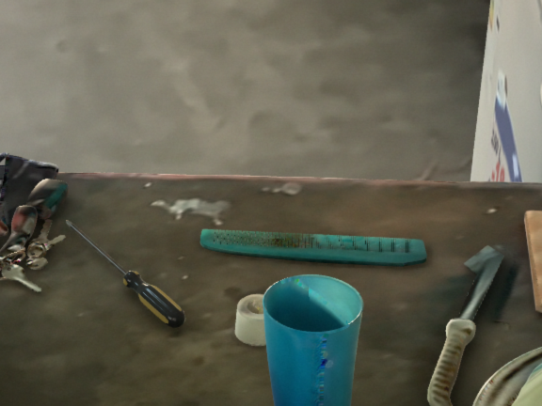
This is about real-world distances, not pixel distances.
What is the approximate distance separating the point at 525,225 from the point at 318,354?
414mm

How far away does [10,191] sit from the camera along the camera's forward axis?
2295 mm

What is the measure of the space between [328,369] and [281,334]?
47 millimetres

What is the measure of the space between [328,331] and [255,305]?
0.742 feet

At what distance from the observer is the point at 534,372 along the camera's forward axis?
2.050 m

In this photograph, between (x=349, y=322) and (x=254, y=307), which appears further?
(x=254, y=307)

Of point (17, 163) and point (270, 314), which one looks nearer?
point (270, 314)

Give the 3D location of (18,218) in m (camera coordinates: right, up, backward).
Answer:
(-0.224, -0.014, -2.240)

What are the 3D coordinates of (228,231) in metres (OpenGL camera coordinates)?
(-0.038, -0.026, -2.257)

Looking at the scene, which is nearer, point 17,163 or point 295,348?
point 295,348

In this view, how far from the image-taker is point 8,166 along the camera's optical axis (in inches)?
91.30

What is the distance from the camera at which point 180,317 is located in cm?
212.8

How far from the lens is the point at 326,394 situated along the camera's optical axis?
76.84 inches

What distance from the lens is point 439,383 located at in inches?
81.16

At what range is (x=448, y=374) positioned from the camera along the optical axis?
207.2cm

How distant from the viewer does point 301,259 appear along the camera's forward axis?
2226 millimetres
